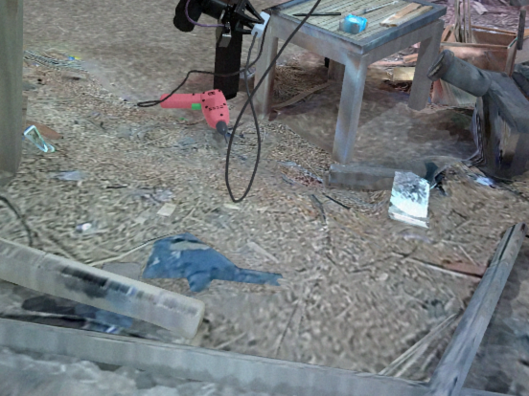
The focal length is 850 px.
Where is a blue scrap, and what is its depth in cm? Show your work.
Pixel: (175, 249)
Edge pixels: (150, 251), (280, 285)
Apparent size = √((280 − 150)² + (285 − 251)²) = 134 px
Real size ≈ 30.3 cm
Depth = focal length × real size ÷ apparent size = 850 × 30.3 ÷ 134 = 192.2 cm
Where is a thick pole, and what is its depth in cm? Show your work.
Pixel: (146, 307)
Edge pixels: (39, 290), (51, 253)
Apparent size = √((51 − 39)² + (290 − 253)²) = 39 px
Real size ≈ 8.0 cm
Depth = focal length × real size ÷ apparent size = 850 × 8.0 ÷ 39 = 174.4 cm
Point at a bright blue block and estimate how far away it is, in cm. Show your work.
Pixel: (355, 28)
Edge pixels: (339, 21), (366, 27)
Apparent size = √((366 − 339)² + (27 − 21)²) = 28 px
Real size ≈ 7.3 cm
Depth = focal length × real size ÷ apparent size = 850 × 7.3 ÷ 28 = 221.6 cm
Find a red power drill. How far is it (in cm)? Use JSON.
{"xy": [212, 112], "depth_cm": 240.6}
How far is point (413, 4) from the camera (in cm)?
237.0
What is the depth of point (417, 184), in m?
2.12
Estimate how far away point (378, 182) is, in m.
2.18
